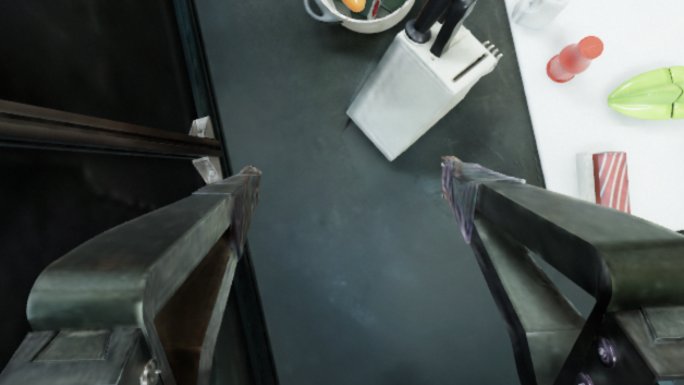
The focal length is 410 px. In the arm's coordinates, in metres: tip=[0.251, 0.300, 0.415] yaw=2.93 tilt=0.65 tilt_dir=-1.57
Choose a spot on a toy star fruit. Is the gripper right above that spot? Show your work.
Toy star fruit: pixel (642, 100)
Spot straight below the gripper: (381, 173)
Offset right in the picture ~ 0.253 m
Offset up in the picture ~ 0.062 m
Picture right, in the arm's axes = (cos(yaw), sin(yaw)) = (cos(2.93), sin(2.93)) = (-0.978, 0.210)
Picture up, in the arm's axes = (-sin(yaw), cos(yaw)) = (-0.210, -0.978)
Move = offset right * picture right + offset up * picture up = 0.253 * (-0.978, 0.210) + 0.062 * (-0.210, -0.978) = (-0.260, -0.008) m
Goal = tip + move = (0.251, 0.300) + (-0.260, -0.008) = (-0.009, 0.292) m
Distance to move = sqrt((-0.260)**2 + (-0.008)**2) = 0.260 m
Lined up (within 0.02 m)? 0.260 >= 0.02, so no
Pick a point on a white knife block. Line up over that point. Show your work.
White knife block: pixel (393, 106)
Spot straight below the gripper: (381, 173)
Offset right in the picture ~ 0.016 m
Offset up in the picture ~ 0.063 m
Picture right, in the arm's axes = (cos(yaw), sin(yaw)) = (cos(2.93), sin(2.93)) = (-0.978, 0.210)
Picture up, in the arm's axes = (-sin(yaw), cos(yaw)) = (-0.210, -0.978)
Move = offset right * picture right + offset up * picture up = 0.016 * (-0.978, 0.210) + 0.063 * (-0.210, -0.978) = (-0.029, -0.058) m
Goal = tip + move = (0.251, 0.300) + (-0.029, -0.058) = (0.222, 0.242) m
Distance to move = sqrt((-0.029)**2 + (-0.058)**2) = 0.065 m
Lined up before moving (within 0.02 m)? 0.065 >= 0.02, so no
